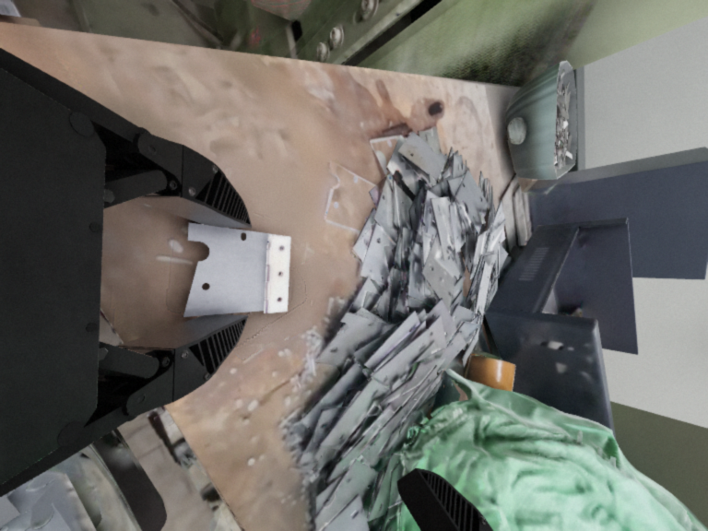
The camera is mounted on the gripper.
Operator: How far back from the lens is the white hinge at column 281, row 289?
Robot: It's roughly 197 millimetres from the lens.
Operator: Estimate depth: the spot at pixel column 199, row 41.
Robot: It's about 704 millimetres away.
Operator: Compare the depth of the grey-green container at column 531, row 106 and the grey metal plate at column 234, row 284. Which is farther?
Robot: The grey-green container is more distant.
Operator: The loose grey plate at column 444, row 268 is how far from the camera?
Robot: The depth is 289 millimetres.
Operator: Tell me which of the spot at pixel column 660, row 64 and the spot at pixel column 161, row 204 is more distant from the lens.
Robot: The spot at pixel column 660, row 64 is the more distant one.
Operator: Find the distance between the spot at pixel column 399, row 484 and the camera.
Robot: Maybe 169 millimetres.
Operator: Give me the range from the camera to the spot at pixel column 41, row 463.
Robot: Its depth is about 67 millimetres.
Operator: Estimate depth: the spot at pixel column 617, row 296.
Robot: Depth: 575 millimetres.
